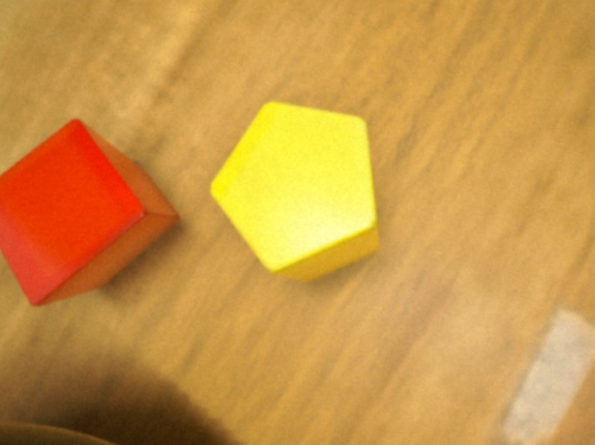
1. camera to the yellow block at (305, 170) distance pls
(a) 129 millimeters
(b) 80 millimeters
(b)
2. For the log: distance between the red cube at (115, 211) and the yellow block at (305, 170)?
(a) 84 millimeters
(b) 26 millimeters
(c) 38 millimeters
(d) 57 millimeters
(d)
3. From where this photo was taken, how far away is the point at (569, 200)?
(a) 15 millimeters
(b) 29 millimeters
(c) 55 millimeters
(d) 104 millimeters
(d)
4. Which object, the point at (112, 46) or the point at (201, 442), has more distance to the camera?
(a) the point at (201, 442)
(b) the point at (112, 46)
(b)
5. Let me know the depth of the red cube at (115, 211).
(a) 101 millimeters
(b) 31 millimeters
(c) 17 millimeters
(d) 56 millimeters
(a)
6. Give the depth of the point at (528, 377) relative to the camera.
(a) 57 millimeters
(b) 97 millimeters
(b)
